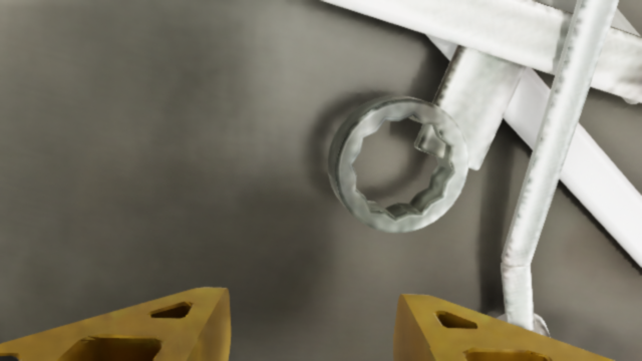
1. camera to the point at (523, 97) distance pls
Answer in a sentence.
The point at (523, 97) is at a depth of 6.5 inches.
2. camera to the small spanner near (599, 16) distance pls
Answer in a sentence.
The small spanner near (599, 16) is at a depth of 5.4 inches.
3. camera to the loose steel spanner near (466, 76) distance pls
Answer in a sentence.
The loose steel spanner near (466, 76) is at a depth of 6.0 inches.
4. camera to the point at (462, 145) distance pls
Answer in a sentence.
The point at (462, 145) is at a depth of 6.1 inches.
